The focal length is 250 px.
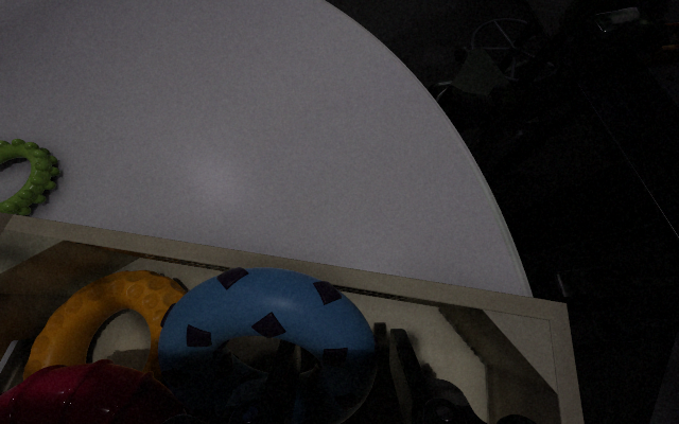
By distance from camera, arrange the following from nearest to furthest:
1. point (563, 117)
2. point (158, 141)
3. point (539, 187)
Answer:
1. point (158, 141)
2. point (563, 117)
3. point (539, 187)

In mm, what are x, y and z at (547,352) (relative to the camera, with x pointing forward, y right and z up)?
(103, 87, -59)

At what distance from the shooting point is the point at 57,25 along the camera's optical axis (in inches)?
10.02

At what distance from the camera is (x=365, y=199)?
18.5 cm

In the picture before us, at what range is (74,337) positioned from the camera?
0.446 ft

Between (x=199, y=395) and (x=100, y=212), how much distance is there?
0.530 feet

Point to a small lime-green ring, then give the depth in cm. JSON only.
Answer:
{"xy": [20, 208], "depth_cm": 17.6}

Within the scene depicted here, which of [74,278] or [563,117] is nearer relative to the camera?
[74,278]

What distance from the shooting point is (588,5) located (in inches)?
7.06

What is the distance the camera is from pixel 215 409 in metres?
0.110

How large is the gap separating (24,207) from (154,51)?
173mm

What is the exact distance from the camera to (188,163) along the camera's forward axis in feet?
0.646

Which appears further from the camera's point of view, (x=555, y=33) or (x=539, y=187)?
(x=539, y=187)

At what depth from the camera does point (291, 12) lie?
0.851 ft

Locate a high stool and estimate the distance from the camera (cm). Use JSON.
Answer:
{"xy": [514, 52], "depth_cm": 128.6}

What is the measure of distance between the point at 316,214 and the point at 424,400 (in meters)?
0.125

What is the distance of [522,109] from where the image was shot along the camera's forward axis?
0.888 ft

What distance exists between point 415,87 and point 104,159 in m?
0.269

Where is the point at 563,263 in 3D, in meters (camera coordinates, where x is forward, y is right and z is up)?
(1.221, 1.114, -0.256)
